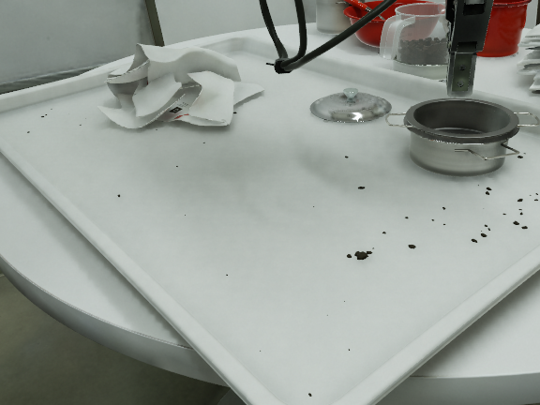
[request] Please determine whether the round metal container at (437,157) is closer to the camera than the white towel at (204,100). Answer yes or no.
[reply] Yes.
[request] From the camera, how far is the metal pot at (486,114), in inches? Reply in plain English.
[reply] I'd say 21.2 inches.
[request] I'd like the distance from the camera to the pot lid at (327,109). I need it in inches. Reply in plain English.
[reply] The camera is 25.2 inches from the pot lid at (327,109).
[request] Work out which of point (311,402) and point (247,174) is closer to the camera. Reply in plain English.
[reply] Point (311,402) is nearer the lens.
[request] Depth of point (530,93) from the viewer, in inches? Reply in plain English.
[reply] 27.0 inches.
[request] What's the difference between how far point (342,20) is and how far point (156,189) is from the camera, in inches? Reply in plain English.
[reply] Close to 18.3 inches.
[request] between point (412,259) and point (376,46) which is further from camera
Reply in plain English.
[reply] That would be point (376,46).
